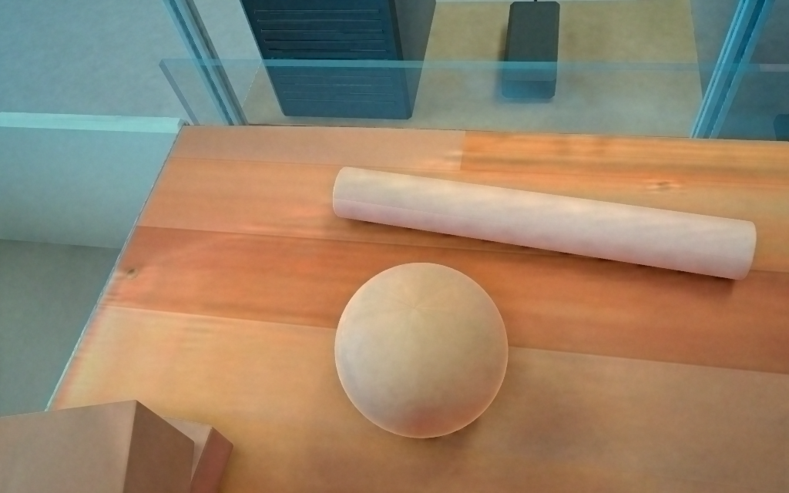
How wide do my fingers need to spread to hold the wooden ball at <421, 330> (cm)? Approximately 3.9cm.
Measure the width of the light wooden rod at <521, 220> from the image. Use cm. Approximately 1.6cm.
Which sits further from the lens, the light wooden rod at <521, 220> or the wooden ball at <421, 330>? The light wooden rod.
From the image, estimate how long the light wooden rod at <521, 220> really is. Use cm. Approximately 11.5cm.
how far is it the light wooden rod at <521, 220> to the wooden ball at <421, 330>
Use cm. Approximately 5.9cm.
